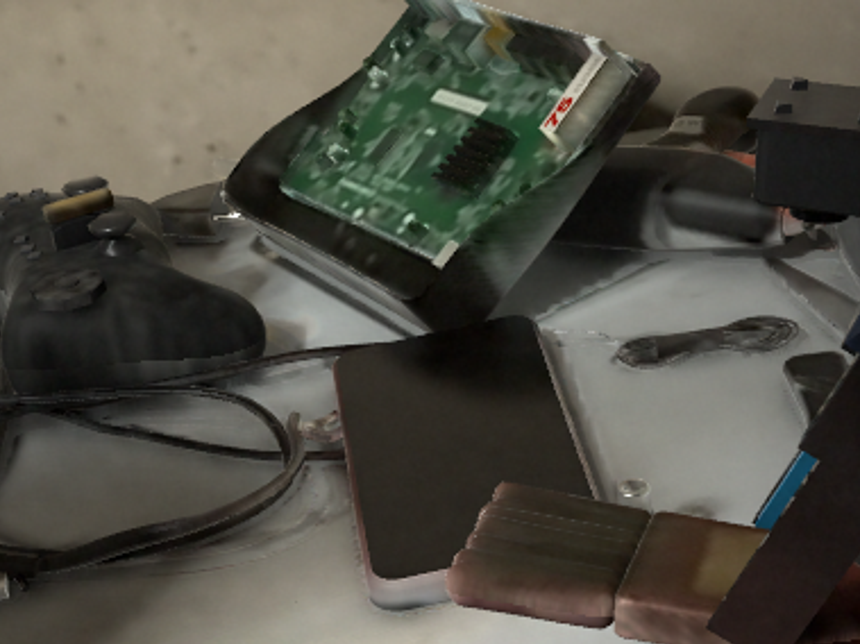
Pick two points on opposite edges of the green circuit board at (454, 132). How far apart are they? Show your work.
Actual size ~ 10.6 cm
Edges: (382, 235), (534, 20)
Size in the image = sqrt((534 - 382)**2 + (235 - 20)**2) = 263 px
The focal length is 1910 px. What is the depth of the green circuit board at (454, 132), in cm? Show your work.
Distance = focal length * actual size / size in the image = 1910 * 10.6 / 263 = 77.0 cm
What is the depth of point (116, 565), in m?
0.63
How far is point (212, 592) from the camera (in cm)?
60.8
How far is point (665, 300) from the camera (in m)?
0.74
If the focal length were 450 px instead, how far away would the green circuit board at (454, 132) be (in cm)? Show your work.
Distance = focal length * actual size / size in the image = 450 * 10.6 / 263 = 18.1 cm
